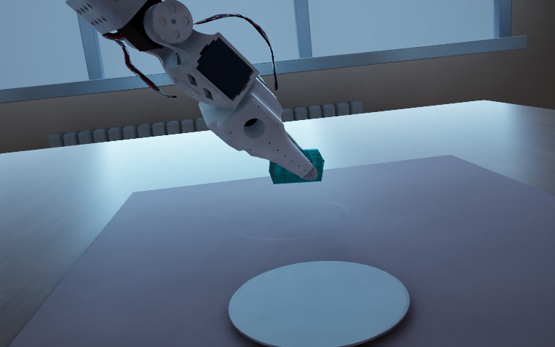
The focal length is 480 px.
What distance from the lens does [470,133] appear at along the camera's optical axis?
2.169 ft

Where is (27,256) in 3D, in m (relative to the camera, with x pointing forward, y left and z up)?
(0.358, 0.186, -0.062)

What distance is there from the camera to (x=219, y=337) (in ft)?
0.723

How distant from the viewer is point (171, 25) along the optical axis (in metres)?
0.276

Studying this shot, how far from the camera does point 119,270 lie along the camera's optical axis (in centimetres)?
30.8

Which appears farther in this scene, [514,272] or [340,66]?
[340,66]

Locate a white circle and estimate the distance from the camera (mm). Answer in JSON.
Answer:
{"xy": [327, 315], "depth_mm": 223}

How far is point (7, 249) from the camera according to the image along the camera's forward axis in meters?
0.377

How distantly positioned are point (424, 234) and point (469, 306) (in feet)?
0.308

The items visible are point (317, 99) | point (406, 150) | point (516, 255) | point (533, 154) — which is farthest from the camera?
point (317, 99)

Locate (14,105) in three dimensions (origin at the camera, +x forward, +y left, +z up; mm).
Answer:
(1844, 1012, 260)

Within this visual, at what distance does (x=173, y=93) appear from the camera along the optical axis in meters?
1.886

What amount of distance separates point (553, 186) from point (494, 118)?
0.406 meters

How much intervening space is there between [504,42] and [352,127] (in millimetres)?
1309

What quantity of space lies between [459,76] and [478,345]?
195.2cm

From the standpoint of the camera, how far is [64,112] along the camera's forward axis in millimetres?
1865

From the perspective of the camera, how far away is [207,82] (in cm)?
29.3

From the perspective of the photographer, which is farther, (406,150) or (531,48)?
(531,48)
